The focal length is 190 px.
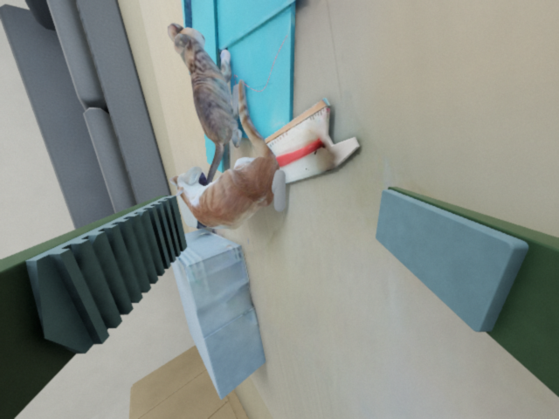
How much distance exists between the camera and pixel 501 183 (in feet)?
0.58

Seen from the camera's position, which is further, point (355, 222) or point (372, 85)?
point (355, 222)

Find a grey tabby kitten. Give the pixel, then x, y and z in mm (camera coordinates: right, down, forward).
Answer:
(189, 47), at (-187, -338, 393)

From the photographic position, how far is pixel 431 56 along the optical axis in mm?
194

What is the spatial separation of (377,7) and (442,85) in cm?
12.3

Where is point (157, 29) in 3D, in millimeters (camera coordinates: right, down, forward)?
(-585, -866, 904)

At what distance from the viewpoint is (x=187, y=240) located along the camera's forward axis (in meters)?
0.92

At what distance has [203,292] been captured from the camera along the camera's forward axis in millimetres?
644

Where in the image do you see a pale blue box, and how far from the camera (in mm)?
(219, 308), 694 mm

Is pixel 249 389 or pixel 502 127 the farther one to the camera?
pixel 249 389

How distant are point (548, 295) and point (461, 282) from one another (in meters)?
0.01

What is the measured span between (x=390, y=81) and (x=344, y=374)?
56.0 centimetres

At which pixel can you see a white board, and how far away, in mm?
[314, 148], 319 mm

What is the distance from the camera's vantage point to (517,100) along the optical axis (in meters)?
0.16

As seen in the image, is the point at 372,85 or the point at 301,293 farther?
the point at 301,293

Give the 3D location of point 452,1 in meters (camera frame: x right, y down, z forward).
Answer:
(0.160, -0.193, 0.174)

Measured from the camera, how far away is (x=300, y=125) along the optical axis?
0.33 m

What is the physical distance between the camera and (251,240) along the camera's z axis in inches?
25.11

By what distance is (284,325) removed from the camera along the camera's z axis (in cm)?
59.9

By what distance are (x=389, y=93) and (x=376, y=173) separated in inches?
3.80
